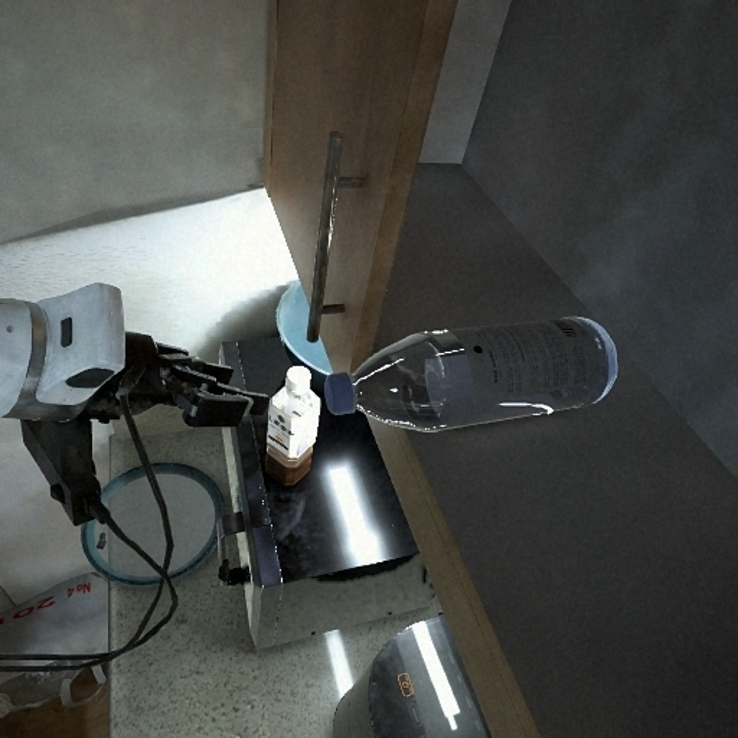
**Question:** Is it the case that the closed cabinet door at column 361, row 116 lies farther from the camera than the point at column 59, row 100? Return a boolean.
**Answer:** False

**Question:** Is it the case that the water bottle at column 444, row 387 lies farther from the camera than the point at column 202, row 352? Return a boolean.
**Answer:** False

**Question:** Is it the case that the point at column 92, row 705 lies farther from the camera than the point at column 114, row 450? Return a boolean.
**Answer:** True

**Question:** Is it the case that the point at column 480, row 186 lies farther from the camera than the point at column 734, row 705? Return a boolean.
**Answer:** True

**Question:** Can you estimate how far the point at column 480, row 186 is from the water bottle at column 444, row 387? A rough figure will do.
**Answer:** Around 20 inches

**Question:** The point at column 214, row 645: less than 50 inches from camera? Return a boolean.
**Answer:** True

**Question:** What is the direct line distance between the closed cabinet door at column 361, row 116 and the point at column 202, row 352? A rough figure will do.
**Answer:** Around 29 inches

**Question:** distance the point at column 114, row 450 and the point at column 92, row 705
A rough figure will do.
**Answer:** Around 36 inches

